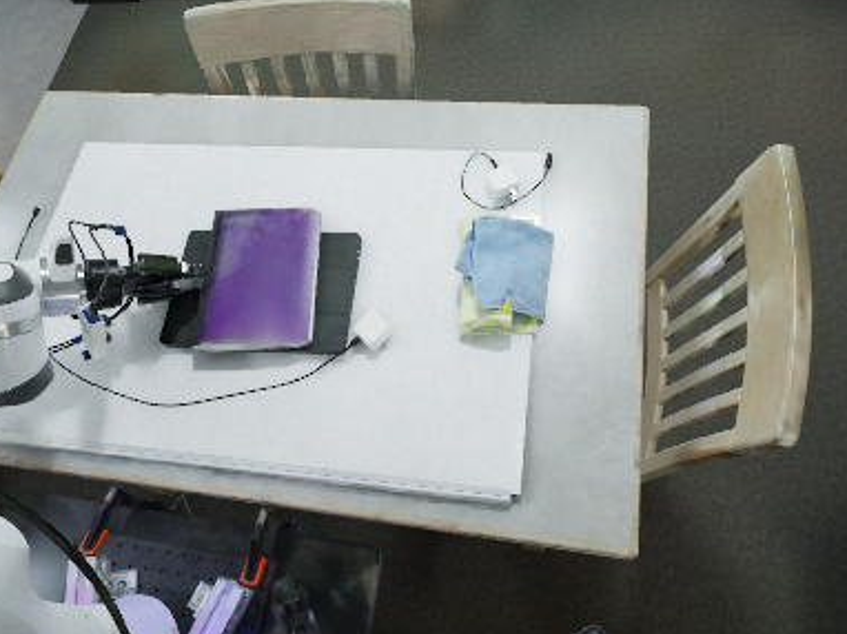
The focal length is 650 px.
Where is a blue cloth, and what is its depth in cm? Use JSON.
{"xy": [522, 278], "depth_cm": 98.2}
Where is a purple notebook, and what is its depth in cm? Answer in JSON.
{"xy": [267, 298], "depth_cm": 102.9}
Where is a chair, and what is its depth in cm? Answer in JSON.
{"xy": [783, 371], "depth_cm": 78.1}
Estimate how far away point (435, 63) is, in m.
2.27
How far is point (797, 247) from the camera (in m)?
0.83
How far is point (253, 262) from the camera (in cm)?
106.1
